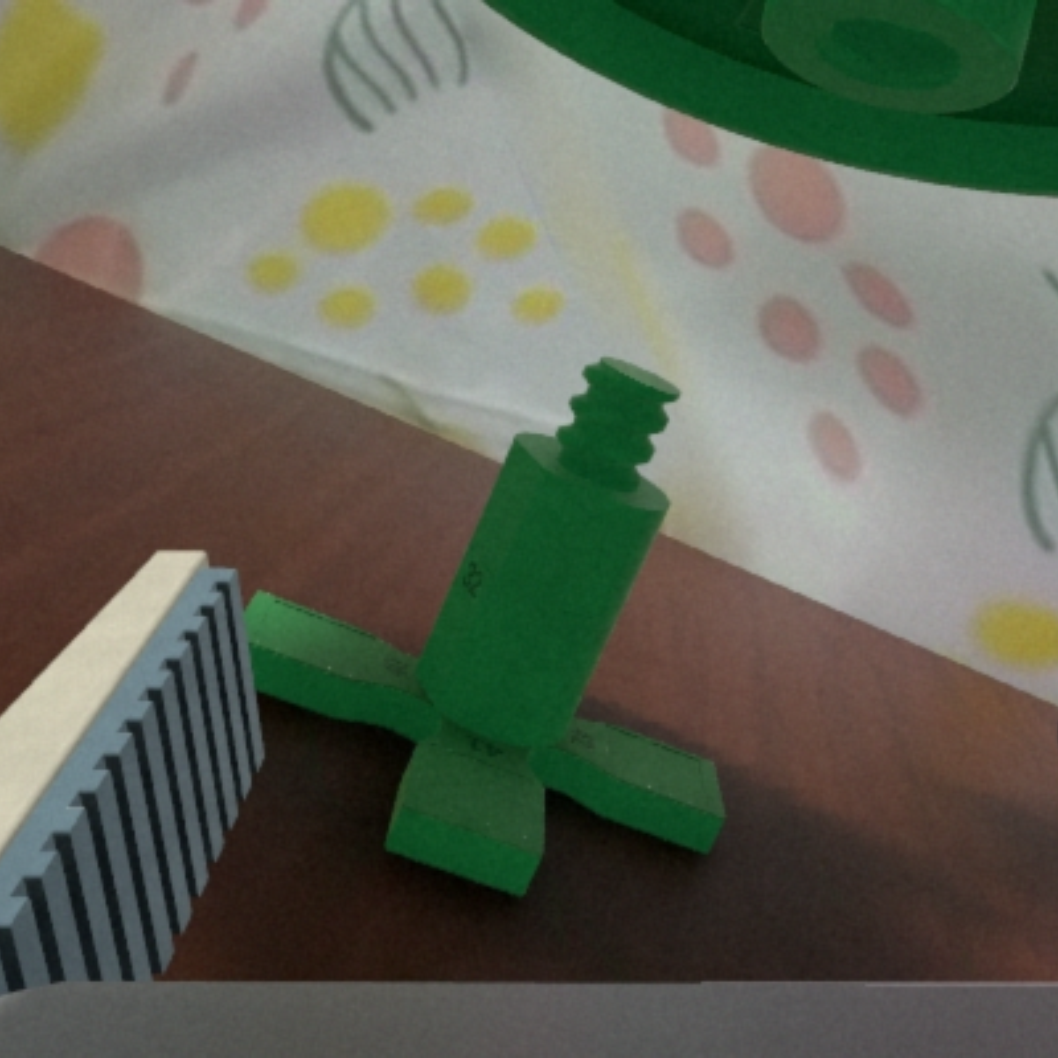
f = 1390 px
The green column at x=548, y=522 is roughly 0.041 m across.
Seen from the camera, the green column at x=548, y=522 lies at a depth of 0.326 m.
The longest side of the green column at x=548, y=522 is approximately 0.097 m.
